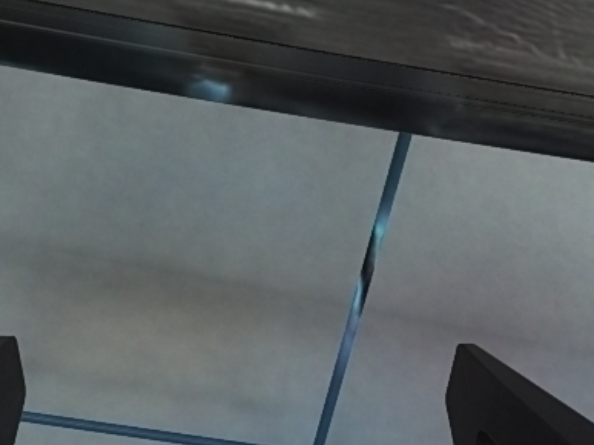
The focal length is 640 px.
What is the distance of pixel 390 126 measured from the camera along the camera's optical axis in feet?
0.722

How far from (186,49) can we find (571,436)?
6.12 inches

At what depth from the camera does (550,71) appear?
0.220 meters

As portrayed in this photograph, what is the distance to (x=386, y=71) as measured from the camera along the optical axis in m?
0.207

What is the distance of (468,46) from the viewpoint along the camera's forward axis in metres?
0.218

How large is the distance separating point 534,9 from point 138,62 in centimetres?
14.3

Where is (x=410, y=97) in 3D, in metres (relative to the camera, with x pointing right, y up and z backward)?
(0.036, 0.041, -0.206)

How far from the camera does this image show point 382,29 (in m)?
0.214

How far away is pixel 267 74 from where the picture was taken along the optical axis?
200mm

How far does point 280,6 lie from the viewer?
0.210 metres

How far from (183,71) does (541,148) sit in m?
0.126

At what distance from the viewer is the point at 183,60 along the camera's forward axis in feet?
0.643

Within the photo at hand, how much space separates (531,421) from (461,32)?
0.164 meters

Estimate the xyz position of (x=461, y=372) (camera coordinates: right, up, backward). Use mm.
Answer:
(28, -26, -112)

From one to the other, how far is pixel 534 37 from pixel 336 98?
0.251 ft

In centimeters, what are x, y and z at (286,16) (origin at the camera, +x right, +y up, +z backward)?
(-0.4, 6.9, -20.9)

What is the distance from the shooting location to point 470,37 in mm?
220
